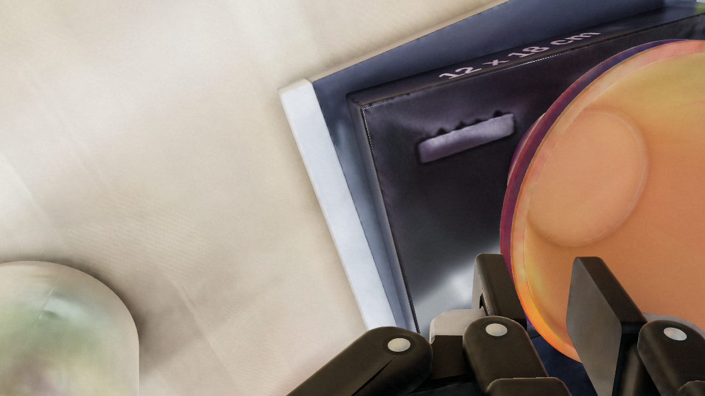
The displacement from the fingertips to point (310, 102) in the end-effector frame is 7.2 centimeters to the left, 2.8 centimeters up and 11.8 centimeters forward.
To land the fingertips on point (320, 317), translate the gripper 7.6 centimeters to the left, 8.3 centimeters down and 13.6 centimeters forward.
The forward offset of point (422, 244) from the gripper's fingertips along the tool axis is 10.2 centimeters.
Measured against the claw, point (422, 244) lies left.
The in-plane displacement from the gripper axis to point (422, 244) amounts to 2.6 centimeters to the left and 2.9 centimeters down.
